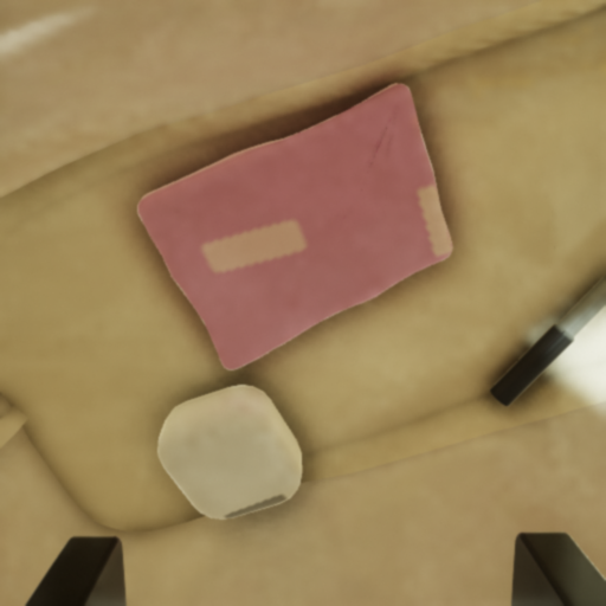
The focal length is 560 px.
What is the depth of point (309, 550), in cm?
17.9
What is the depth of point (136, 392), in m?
0.19
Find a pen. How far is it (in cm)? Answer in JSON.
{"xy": [520, 378], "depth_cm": 17.9}
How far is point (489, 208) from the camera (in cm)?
16.6
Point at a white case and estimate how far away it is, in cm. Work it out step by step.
Location: (247, 452)
Opposite edges: (168, 474), (292, 432)
Size in pixels = √((292 − 168)² + (474 − 432)²) = 131 px
Actual size ≈ 4.1 cm
Depth = focal length × actual size / size in pixels = 560 × 4.1 / 131 = 17.5 cm
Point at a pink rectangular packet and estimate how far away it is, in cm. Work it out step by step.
Location: (233, 225)
Opposite edges: (179, 287), (430, 161)
Size in pixels = √((430 − 179)² + (287 − 161)²) = 281 px
Actual size ≈ 7.8 cm
Depth = focal length × actual size / size in pixels = 560 × 7.8 / 281 = 15.5 cm
